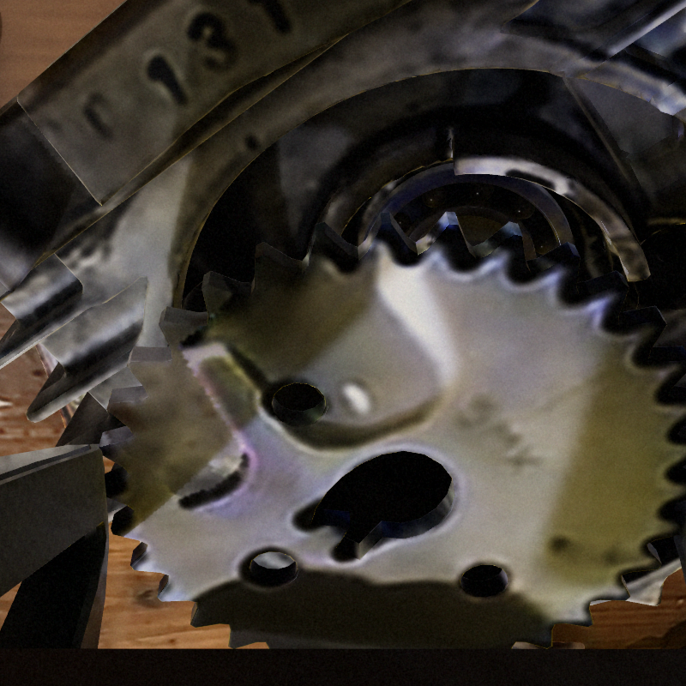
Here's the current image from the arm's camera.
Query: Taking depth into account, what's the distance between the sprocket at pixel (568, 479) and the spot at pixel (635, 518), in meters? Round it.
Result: around 0.01 m
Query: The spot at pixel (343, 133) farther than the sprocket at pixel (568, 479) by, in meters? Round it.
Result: around 0.03 m
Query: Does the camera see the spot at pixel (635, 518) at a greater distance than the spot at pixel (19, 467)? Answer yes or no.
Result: yes
